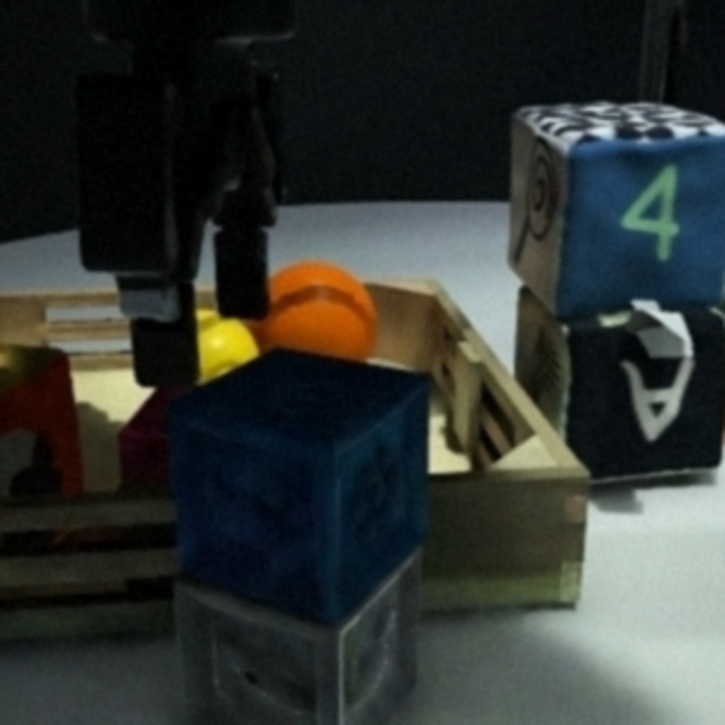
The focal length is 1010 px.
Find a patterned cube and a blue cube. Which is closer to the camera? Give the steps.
Patterned cube: pixel (630, 214), depth ≈ 41.6 cm
Blue cube: pixel (318, 470), depth ≈ 25.4 cm
Depths: 25.4 < 41.6
Answer: blue cube
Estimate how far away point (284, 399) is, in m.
0.284
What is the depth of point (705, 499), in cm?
44.9
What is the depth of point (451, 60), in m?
1.240
